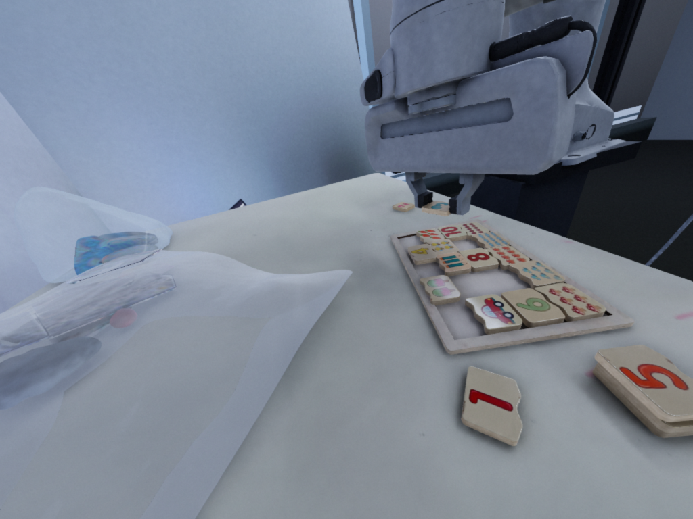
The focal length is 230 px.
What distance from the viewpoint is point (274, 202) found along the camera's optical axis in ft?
2.22

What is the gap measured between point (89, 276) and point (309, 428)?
0.38 metres

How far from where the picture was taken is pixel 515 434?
117 millimetres

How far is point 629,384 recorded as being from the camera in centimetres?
11.7

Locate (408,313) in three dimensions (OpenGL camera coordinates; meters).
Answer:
(0.057, -0.050, -0.208)

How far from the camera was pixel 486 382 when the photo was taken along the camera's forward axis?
140 millimetres

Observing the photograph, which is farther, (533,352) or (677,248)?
(677,248)

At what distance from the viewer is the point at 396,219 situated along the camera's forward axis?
1.304 ft

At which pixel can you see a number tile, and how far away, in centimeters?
[498, 393], 13.4 centimeters

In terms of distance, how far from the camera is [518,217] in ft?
1.44

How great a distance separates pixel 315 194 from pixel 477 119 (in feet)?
1.72

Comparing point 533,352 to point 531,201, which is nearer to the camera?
point 533,352

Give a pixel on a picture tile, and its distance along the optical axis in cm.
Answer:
(449, 294), 20.6 cm

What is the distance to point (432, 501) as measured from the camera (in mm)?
107

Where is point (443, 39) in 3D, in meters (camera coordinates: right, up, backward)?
(0.071, 0.162, -0.166)

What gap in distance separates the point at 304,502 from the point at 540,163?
25.9 cm

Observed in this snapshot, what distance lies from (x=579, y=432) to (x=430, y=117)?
0.25 m

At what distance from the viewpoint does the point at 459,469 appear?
0.375 feet
